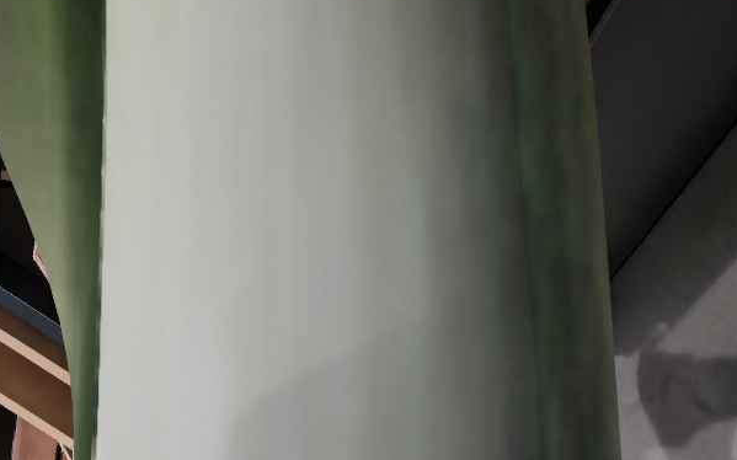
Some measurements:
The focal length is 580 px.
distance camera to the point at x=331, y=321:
55 millimeters
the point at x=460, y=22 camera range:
65 millimeters
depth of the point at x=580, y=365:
62 millimeters
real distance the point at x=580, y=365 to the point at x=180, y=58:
57 millimeters
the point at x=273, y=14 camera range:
64 millimeters
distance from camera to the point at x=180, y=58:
67 millimeters
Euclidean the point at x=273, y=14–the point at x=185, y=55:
12 millimeters
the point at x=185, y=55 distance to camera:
67 millimeters
